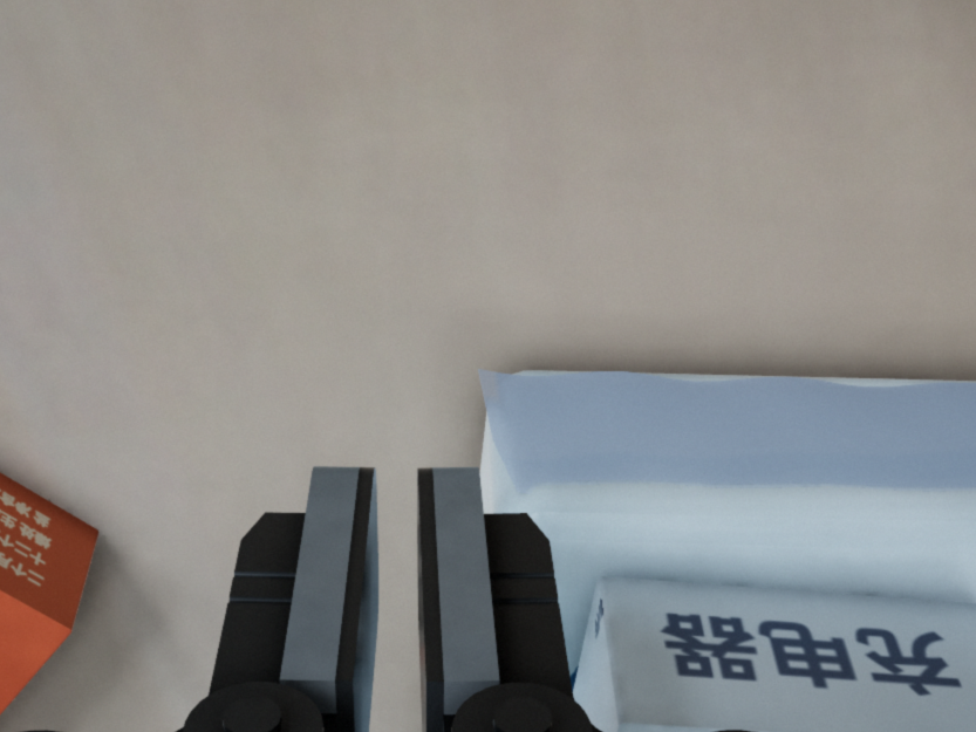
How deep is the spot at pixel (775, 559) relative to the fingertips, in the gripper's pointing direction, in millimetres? Around 51 millimetres
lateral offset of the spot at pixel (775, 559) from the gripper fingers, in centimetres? Right 6 centimetres
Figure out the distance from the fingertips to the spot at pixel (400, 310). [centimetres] Around 10 centimetres
